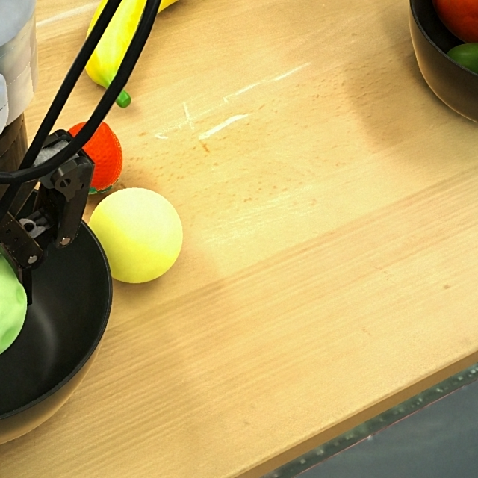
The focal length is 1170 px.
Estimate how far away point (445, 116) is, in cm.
84.5
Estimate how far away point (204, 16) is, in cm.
89.7
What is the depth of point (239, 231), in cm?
76.7
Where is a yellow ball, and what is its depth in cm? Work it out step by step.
Position in the image: (149, 219)
Edges: (119, 190), (158, 276)
Size in the image = √((158 − 119)² + (276 − 190)²) = 94 px
Physical size ≈ 5.8 cm
Depth = focal length × physical size ÷ size in the image = 1170 × 5.8 ÷ 94 = 72.2 cm
